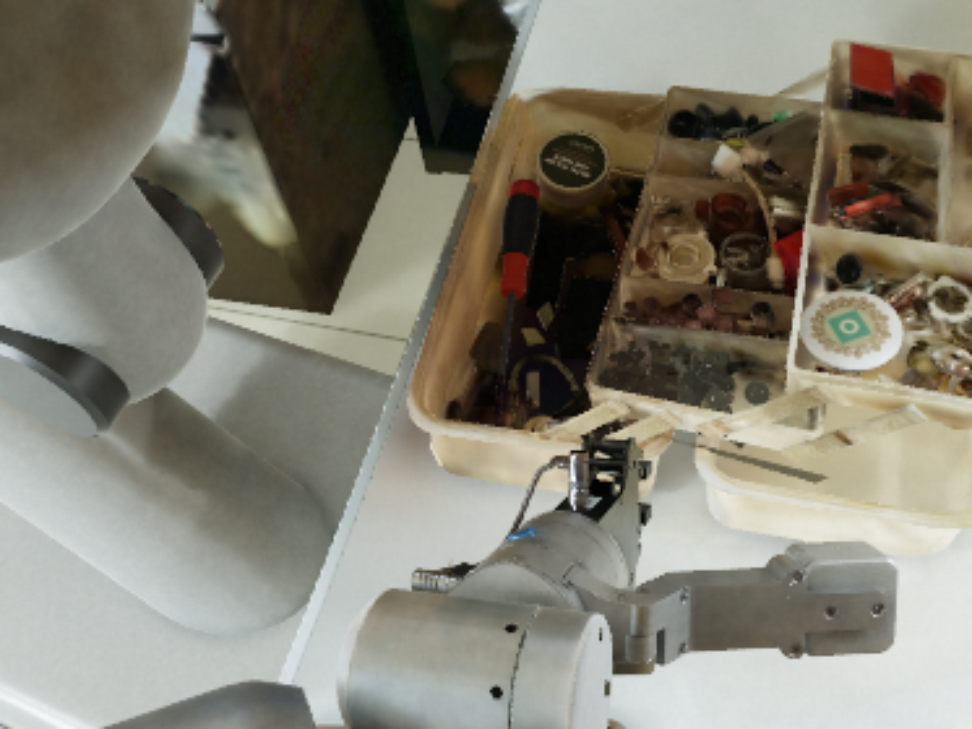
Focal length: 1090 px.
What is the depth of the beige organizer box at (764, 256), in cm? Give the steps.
True size: about 34.0 cm
Opposite edges: (732, 528), (784, 88)
Apparent size = sqrt((784 - 732)^2 + (528 - 88)^2) = 443 px
Depth = focal length * true size / apparent size = 1090 * 34.0 / 443 = 83.7 cm
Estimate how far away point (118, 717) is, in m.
1.01
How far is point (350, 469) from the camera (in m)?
1.12
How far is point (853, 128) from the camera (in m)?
0.76
